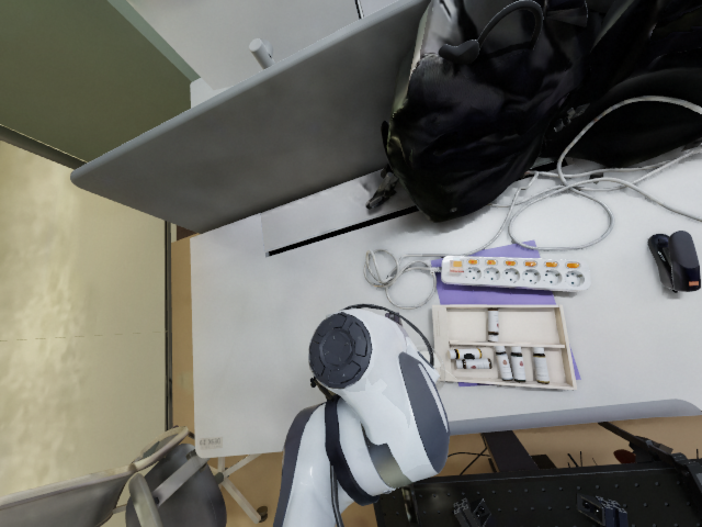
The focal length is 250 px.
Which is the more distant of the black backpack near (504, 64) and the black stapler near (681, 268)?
The black stapler.
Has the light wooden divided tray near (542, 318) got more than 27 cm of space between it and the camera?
Yes.
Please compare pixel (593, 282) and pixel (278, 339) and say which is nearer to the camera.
Pixel (593, 282).
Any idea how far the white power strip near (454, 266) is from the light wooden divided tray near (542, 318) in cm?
Approx. 23.4 cm.
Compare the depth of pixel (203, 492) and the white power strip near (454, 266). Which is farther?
Pixel (203, 492).
